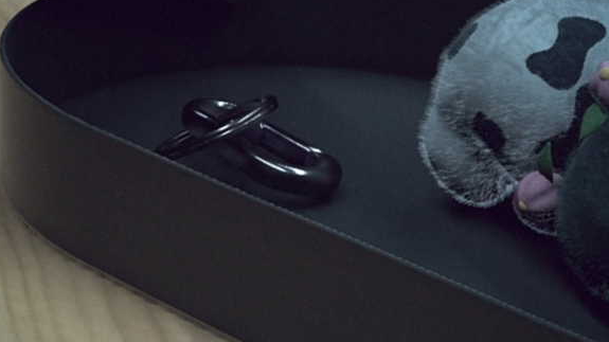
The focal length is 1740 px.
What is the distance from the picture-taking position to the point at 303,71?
46.5 cm

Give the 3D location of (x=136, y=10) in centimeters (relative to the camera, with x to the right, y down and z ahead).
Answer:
(-4.3, -4.1, 44.0)

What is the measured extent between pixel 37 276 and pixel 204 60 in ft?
0.426

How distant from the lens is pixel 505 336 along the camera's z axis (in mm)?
277

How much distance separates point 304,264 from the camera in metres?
0.304

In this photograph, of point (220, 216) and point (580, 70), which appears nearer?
point (220, 216)

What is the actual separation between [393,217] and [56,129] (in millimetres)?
78

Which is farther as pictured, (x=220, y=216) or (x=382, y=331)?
(x=220, y=216)

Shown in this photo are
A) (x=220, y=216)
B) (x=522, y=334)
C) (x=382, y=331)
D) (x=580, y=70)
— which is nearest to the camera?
(x=522, y=334)

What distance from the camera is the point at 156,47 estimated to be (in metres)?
0.449

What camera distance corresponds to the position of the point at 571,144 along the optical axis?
348 millimetres

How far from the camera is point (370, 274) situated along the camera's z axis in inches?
11.57

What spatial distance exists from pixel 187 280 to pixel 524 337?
76 millimetres

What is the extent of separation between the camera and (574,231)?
1.090 ft

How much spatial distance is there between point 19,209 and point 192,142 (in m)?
0.041

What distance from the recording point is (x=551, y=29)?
1.159ft

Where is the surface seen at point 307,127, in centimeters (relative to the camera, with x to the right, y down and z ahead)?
(0.1, -1.1, 42.5)

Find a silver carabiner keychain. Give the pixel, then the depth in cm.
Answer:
(305, 176), 37.4 cm
